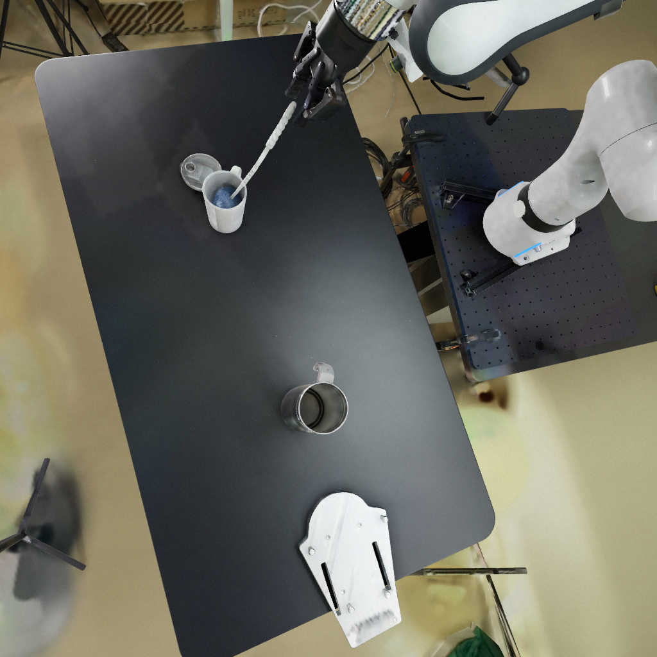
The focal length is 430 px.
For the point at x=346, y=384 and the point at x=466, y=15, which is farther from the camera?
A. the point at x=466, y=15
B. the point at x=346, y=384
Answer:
B. the point at x=346, y=384
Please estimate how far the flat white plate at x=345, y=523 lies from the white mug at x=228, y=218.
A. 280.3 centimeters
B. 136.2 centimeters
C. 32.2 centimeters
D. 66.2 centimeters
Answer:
D. 66.2 centimeters
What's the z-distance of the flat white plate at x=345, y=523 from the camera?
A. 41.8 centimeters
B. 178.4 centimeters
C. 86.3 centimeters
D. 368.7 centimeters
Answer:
C. 86.3 centimeters
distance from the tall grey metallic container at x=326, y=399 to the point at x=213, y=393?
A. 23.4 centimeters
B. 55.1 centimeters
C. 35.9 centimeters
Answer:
A. 23.4 centimeters
